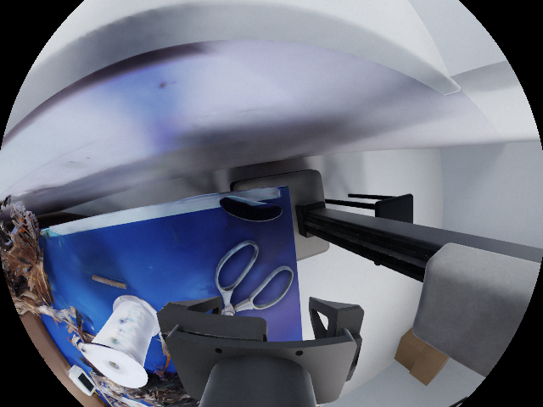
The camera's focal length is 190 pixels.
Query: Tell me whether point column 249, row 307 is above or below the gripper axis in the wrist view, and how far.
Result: down by 2.5 inches
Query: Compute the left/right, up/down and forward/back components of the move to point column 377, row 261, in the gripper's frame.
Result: right by 11.6 inches, down by 2.3 inches, forward by 10.8 inches
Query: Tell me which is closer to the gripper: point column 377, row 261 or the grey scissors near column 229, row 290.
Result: the grey scissors near column 229, row 290
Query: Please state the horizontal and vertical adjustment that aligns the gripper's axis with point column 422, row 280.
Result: right by 13.3 inches, down by 2.7 inches
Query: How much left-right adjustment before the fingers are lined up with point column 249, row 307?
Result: left by 1.1 inches
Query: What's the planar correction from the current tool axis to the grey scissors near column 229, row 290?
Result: left by 2.2 inches, down by 1.1 inches
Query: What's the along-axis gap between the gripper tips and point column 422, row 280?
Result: 5.1 inches
